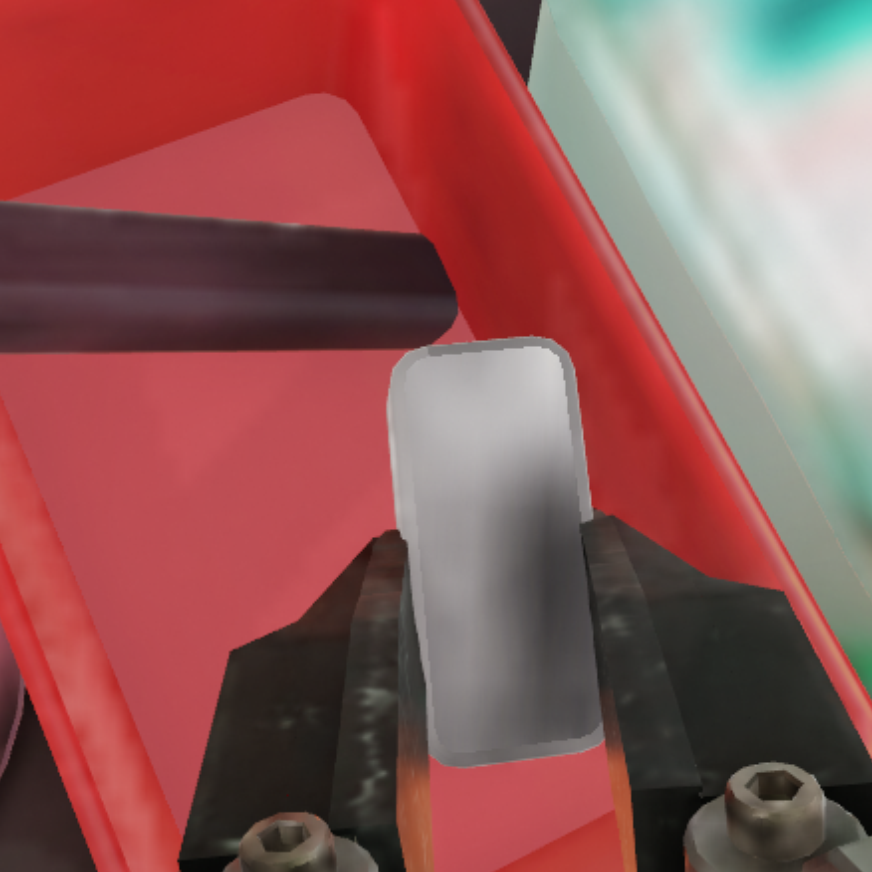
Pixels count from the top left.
**How much farther forward along the gripper's pointing direction is the long dark bar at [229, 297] than the fingertips?**
Along the tool axis, the long dark bar sits beyond the tool tip by 43 mm.

**Verify: TCP axis passes within 15 mm of the long dark bar.**
no

